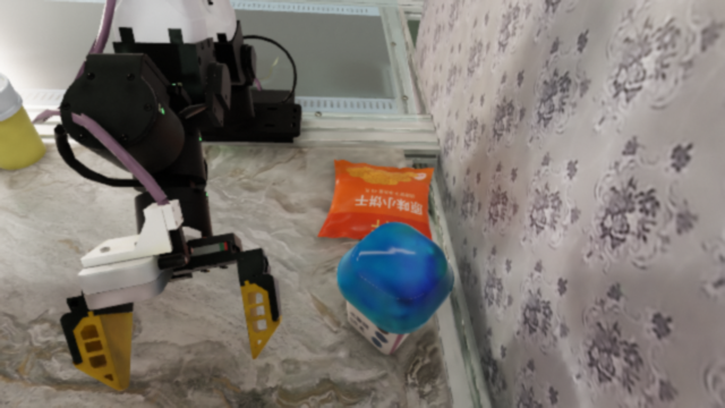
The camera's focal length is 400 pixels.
How far is the point at (77,325) away from the point at (685,286)?
A: 375 millimetres B: 743 millimetres C: 189 millimetres D: 95 millimetres
A
what's the real distance the point at (714,237) to the point at (501,79)
A: 259 millimetres B: 141 millimetres C: 475 millimetres
A
What is the distance between the point at (83,282) and the point at (632,187), measured point to point?
A: 189 millimetres B: 112 millimetres C: 540 millimetres D: 320 millimetres
D
Compare the depth of the point at (632,187) and the point at (77,325). Which is farther?
A: the point at (632,187) B: the point at (77,325)
B
Please determine whether the point at (714,237) is closer to the camera than the point at (632,304).
A: Yes B: No
A
